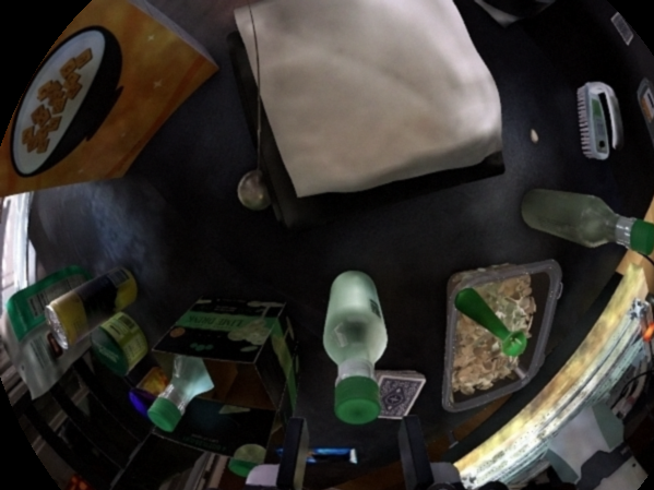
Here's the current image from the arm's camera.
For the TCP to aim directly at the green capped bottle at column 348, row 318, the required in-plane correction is 3 millimeters to the left and 19 millimeters up.
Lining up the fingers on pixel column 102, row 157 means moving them 274 millimeters to the left and 167 millimeters up.
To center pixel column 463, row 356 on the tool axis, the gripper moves 126 millimeters to the right and 70 millimeters down.
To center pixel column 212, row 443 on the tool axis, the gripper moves 111 millimeters to the left and 73 millimeters down.
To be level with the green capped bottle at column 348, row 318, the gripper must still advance 77 millimeters.
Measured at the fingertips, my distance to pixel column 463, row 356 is 196 millimeters.
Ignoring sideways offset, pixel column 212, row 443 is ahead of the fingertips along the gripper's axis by 19 millimeters.
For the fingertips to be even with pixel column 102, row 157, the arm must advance 117 millimeters.
